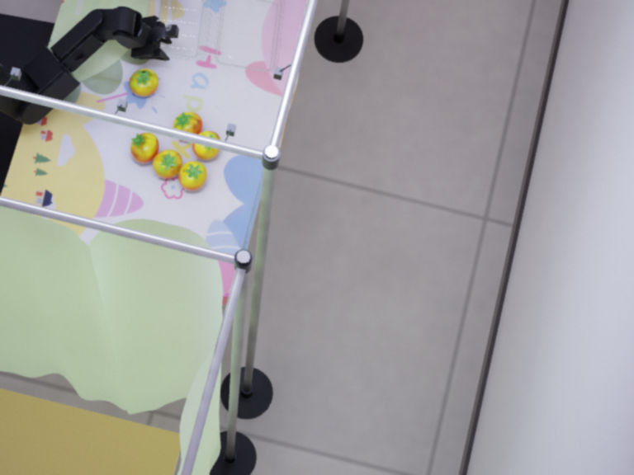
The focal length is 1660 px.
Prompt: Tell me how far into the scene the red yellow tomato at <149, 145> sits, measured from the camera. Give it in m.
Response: It's roughly 4.07 m from the lens.

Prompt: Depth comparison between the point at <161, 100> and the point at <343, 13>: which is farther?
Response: My answer is the point at <343, 13>.

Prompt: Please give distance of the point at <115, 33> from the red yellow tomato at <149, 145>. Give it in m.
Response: The distance is about 0.29 m.

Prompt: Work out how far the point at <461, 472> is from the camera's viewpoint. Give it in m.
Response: Depth: 4.64 m.

